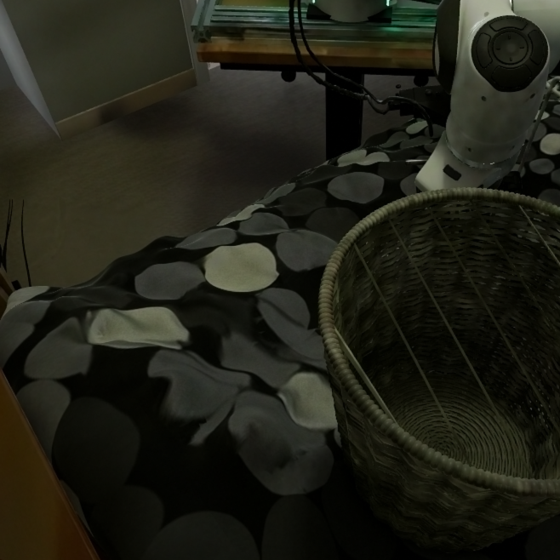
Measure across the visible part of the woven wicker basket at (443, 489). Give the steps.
Physical size ≈ 32.0 cm
Opposite edges: (485, 188), (485, 546)
Apparent size = 546 − 188 = 358 px
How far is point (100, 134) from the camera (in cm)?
226.2
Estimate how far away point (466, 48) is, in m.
0.560
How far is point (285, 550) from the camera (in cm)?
59.4
